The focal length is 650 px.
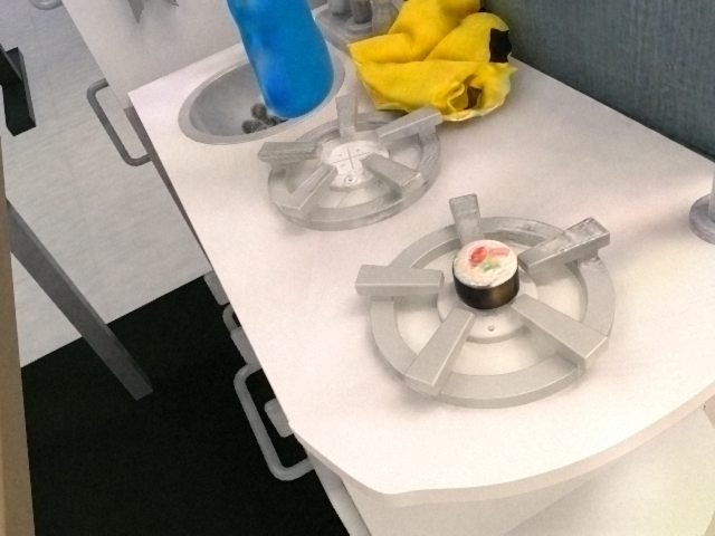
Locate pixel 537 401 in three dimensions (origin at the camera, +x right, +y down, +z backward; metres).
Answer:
(0.086, 0.064, -0.309)

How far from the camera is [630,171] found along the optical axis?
0.406 meters

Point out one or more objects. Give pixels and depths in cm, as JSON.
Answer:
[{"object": "door handle", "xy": [94, 101], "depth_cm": 71.2}, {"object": "yellow cloth", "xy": [449, 50], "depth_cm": 49.5}, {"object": "blue detergent bottle", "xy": [277, 32], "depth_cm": 38.4}, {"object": "sushi roll toy", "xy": [493, 262], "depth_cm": 32.7}]

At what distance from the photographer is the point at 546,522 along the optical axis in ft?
1.628

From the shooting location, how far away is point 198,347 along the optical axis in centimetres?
109.2

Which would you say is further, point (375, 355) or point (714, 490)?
point (714, 490)

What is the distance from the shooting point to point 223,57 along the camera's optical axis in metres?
0.681

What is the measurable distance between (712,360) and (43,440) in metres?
1.014

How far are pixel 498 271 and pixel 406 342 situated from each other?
65 mm

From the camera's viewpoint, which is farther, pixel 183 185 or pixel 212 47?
pixel 212 47

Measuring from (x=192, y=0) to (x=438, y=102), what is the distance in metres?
0.325

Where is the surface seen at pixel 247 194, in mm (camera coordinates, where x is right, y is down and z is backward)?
(-83, -55, -490)

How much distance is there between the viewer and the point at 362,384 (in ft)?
1.116

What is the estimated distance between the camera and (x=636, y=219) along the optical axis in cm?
37.6

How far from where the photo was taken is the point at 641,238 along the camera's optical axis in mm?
365

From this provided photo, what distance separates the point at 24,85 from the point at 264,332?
204.8cm

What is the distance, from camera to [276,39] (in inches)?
15.17

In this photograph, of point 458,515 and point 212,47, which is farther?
point 212,47
